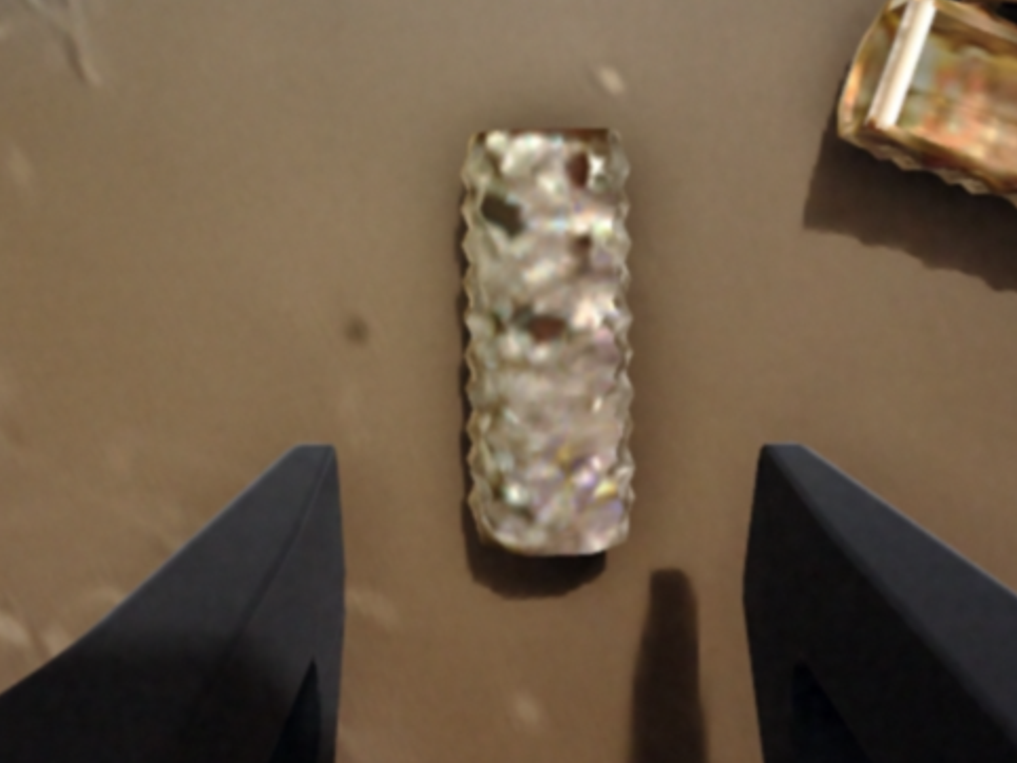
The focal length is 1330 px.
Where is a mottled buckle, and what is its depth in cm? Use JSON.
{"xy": [524, 424], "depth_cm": 10.7}
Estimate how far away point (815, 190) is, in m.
0.121
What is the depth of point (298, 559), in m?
0.073
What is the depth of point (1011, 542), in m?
0.122
